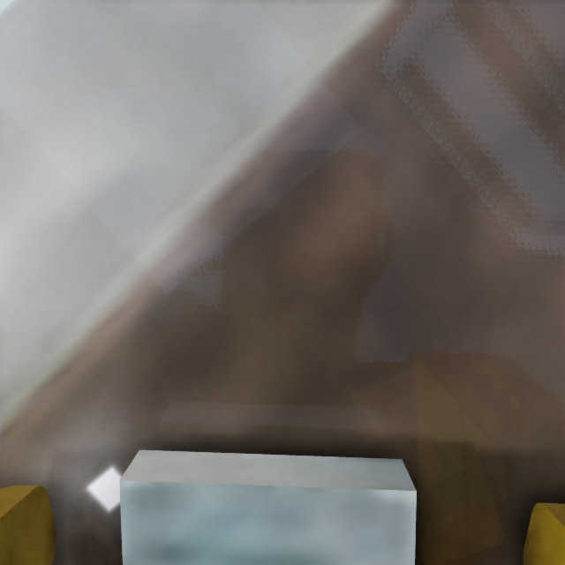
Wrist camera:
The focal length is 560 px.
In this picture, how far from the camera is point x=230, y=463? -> 8.4 cm
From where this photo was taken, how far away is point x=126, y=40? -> 8.7 cm
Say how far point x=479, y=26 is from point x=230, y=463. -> 7.7 cm
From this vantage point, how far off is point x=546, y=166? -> 8.8 cm
